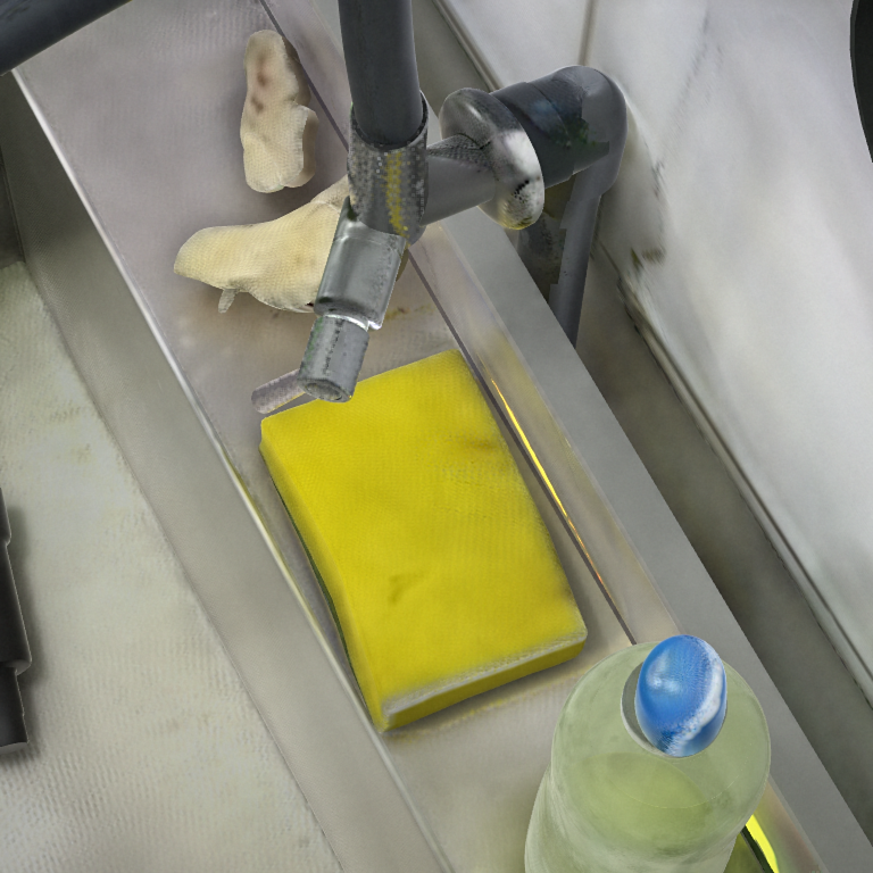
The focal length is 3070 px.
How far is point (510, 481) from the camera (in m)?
1.06
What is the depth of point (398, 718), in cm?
104.4
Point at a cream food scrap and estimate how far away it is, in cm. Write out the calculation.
Pixel: (272, 101)
Edges: (276, 190), (284, 36)
Size in the image = sqrt((284 - 276)**2 + (190 - 36)**2) = 154 px
Physical size ~ 5.7 cm
Depth = focal length * physical size / size in the image = 3070 * 5.7 / 154 = 113.6 cm
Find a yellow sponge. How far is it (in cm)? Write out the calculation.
Pixel: (402, 555)
Edges: (317, 580), (529, 491)
Size in the image = sqrt((529 - 317)**2 + (580 - 491)**2) = 230 px
Physical size ~ 8.1 cm
Depth = focal length * physical size / size in the image = 3070 * 8.1 / 230 = 108.1 cm
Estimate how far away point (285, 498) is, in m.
1.08
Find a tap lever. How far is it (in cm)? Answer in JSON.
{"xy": [347, 340], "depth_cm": 93.1}
